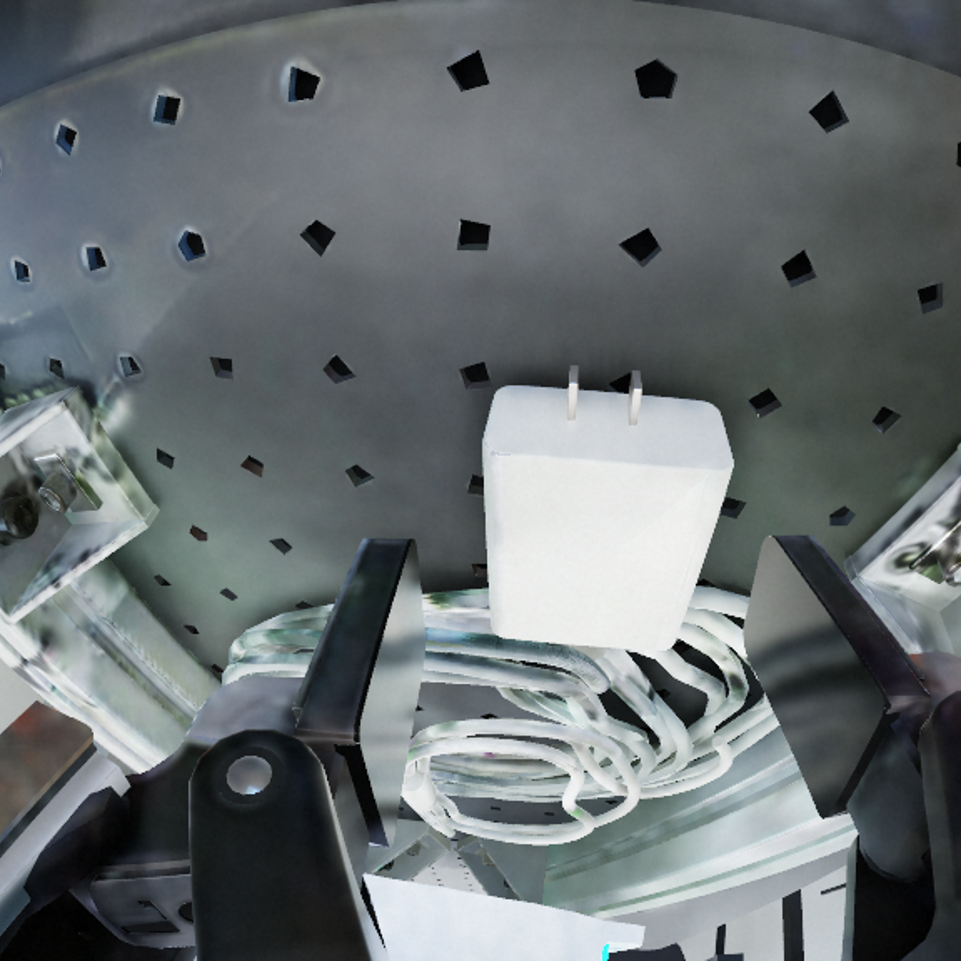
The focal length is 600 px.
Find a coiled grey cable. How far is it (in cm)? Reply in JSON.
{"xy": [596, 741], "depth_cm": 13.1}
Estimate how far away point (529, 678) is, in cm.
13.2
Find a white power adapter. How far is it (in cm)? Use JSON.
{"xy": [641, 476], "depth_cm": 8.6}
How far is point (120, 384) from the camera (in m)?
0.11
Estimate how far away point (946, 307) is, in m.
0.08
